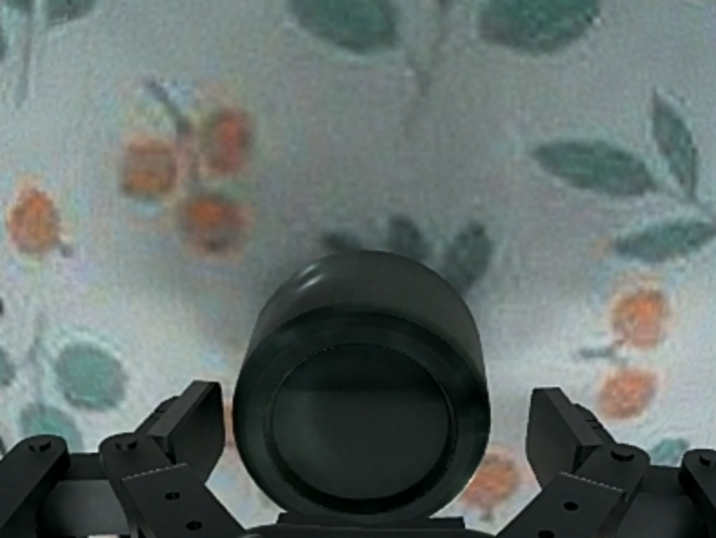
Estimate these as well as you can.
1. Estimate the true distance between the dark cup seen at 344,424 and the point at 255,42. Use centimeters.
around 11.8 centimeters
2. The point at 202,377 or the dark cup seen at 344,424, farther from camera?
the point at 202,377
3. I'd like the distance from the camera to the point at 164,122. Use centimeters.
around 16.7 centimeters
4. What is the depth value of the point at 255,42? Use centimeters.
around 16.1 centimeters
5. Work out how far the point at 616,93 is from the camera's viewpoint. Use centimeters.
around 15.9 centimeters
